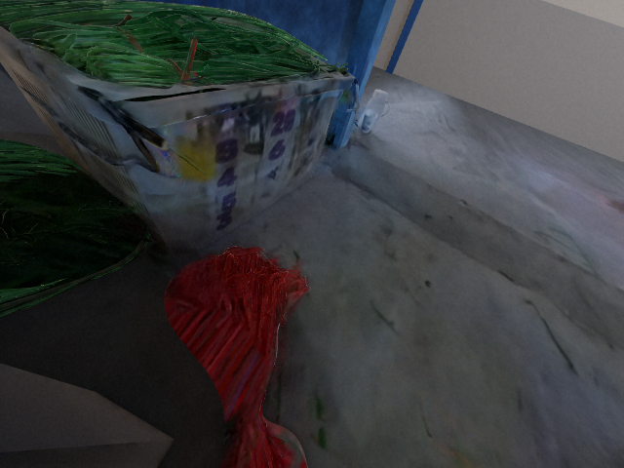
(1) Work out how far the spot at pixel column 36, row 72 is from the camera's viewpoint. Use m. Number only.
Solution: 0.255
(2) Checking: how far is the white bottle seen at column 380, row 99 from the white crate seen at column 193, row 174? Use m. Number only.
Solution: 1.112
(3) Length of the straight line joining the spot at pixel column 198, row 330 and the spot at pixel column 109, row 133? Use m. Number only.
Solution: 0.314
(4) In three-dimensional space, how far apart are the spot at pixel column 189, row 335 and the spot at pixel column 183, row 109? Use m. Number only.
Solution: 0.337
(5) How much more distant from the viewpoint is the white bottle seen at column 380, row 99 than the spot at pixel column 109, row 133? Use m. Number only.
Solution: 0.838
